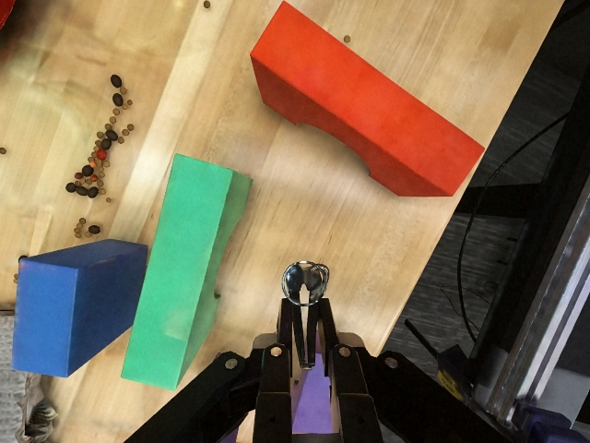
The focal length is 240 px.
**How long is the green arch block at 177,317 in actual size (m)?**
0.150 metres.

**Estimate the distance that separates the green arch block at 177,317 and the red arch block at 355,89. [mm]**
178 millimetres.

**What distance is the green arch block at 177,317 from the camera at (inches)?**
6.0 inches.

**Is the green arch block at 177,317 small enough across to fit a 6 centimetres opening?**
Yes.

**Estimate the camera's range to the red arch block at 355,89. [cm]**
14.1 centimetres.

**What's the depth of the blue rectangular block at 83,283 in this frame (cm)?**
15.5 centimetres.

